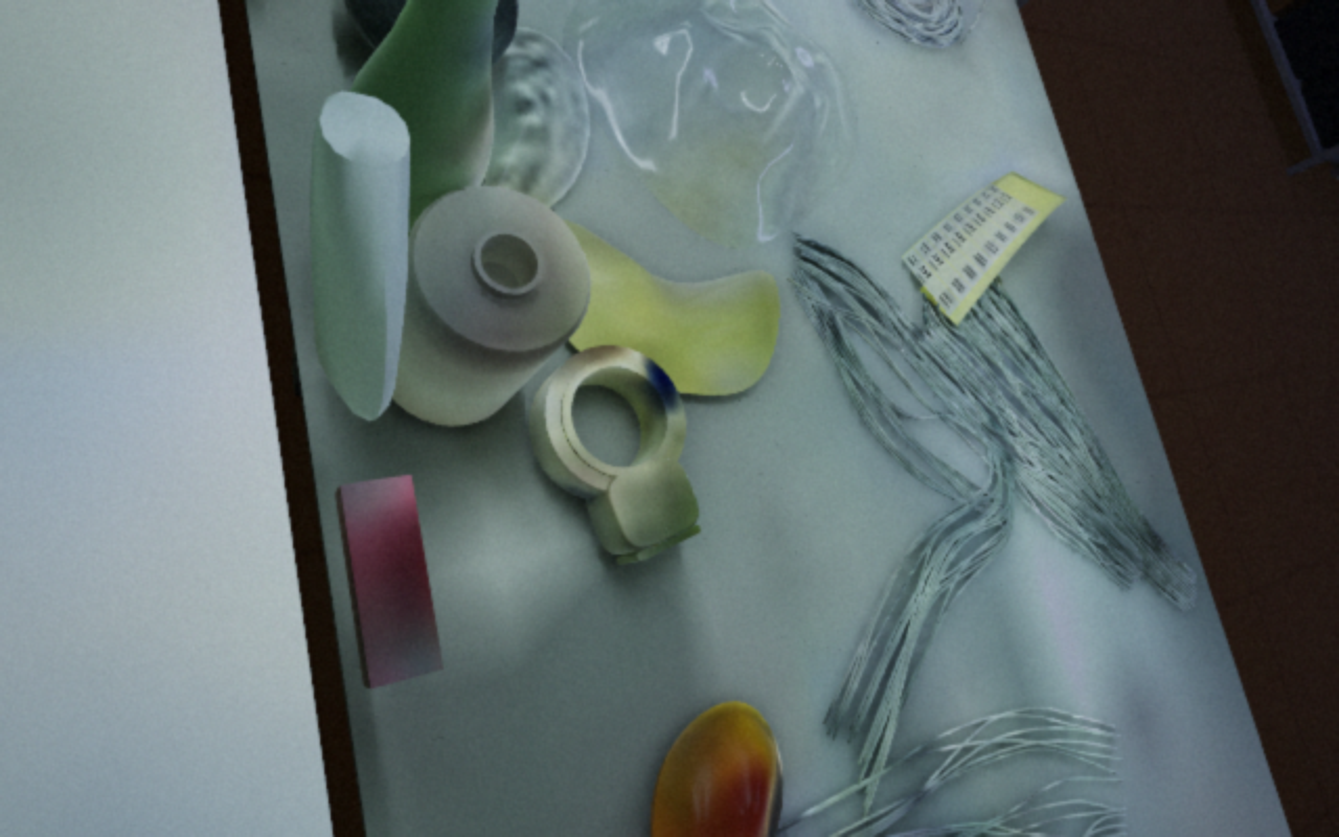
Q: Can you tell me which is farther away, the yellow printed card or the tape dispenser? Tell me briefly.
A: The yellow printed card lies farther out.
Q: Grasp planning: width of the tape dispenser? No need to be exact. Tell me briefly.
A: Approximately 10 cm.
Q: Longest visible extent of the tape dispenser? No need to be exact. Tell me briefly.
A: close to 14 cm
